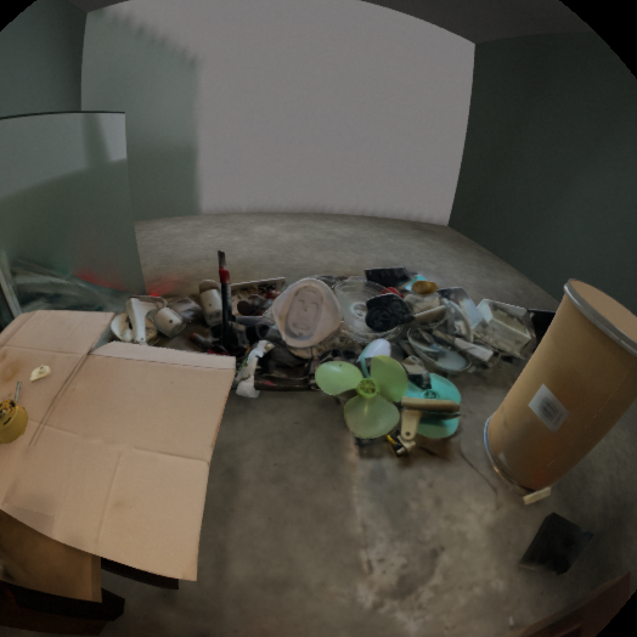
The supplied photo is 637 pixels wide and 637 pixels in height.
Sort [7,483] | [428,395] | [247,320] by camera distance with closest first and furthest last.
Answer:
1. [7,483]
2. [428,395]
3. [247,320]

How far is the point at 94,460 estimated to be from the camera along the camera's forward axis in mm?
296

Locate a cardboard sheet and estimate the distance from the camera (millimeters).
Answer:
(101, 426), 346 millimeters

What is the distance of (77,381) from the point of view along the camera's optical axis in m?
0.406

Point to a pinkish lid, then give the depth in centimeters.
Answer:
[309,306], 121.9 centimeters

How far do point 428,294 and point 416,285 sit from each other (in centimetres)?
8.9

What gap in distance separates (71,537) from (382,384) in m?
1.007

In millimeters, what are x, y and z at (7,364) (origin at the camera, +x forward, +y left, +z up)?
(389, 709, -92)

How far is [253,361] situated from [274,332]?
0.213m

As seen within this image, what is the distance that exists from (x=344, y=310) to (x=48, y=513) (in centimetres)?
138.0

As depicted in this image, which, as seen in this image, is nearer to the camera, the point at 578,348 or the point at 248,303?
the point at 578,348

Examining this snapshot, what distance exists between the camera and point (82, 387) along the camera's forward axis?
1.306ft

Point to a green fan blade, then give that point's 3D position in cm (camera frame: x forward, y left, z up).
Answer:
(375, 410), at (99.5, -20.5, -32.5)

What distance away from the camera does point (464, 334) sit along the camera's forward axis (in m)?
1.330

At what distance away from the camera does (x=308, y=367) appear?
1.158 metres

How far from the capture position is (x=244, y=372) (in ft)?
3.284

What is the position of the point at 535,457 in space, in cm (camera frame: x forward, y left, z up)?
(70.3, -72.8, -44.1)

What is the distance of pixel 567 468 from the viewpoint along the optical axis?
25.60 inches

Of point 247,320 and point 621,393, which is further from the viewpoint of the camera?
point 247,320

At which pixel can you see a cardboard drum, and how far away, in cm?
(556, 422), 63.8 cm

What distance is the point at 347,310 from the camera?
4.796 feet
